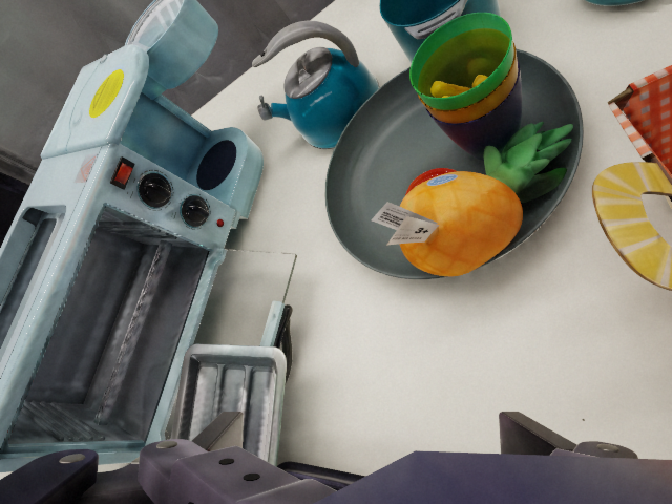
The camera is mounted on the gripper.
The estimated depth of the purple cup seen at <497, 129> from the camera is 32.8 cm.
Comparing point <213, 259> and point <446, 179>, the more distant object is point <213, 259>.
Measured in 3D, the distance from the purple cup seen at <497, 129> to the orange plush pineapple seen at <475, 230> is 10.7 cm.
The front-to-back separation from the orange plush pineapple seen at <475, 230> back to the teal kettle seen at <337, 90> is 19.0 cm.
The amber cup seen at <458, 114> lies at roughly 30.8 cm from the camera.
